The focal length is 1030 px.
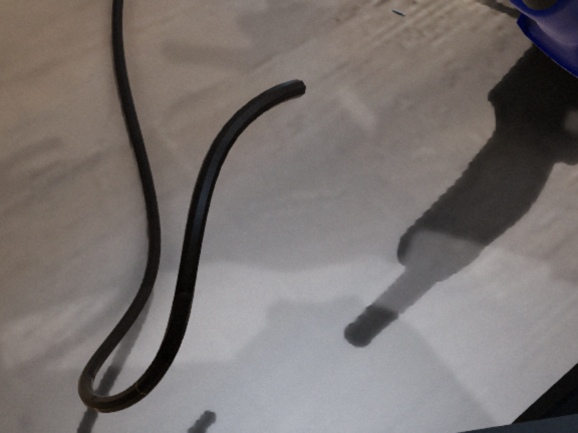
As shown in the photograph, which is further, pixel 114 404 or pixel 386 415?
pixel 386 415

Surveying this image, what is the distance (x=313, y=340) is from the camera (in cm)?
41.9

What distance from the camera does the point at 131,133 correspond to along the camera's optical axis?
17.93 inches

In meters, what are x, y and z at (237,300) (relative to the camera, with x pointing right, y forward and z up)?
(-0.021, 0.425, -0.034)

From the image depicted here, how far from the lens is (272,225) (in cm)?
44.4

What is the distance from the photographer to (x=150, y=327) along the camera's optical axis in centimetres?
41.5

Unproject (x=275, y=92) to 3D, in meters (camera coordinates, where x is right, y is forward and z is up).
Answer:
(-0.004, 0.277, 0.033)

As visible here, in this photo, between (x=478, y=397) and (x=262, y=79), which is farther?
(x=262, y=79)

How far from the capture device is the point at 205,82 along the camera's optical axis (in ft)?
1.57

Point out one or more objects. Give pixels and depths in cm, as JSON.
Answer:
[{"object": "black cable", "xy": [203, 192], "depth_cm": 26.2}]

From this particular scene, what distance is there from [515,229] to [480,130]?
53mm

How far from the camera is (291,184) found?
455 millimetres

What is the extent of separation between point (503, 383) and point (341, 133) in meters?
0.13

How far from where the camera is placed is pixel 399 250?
17.46 inches

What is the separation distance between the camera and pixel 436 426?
40.5 centimetres

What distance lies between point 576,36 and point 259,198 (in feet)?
0.49

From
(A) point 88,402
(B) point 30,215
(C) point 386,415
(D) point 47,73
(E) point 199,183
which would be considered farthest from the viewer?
(D) point 47,73

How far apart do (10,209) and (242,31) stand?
0.14m
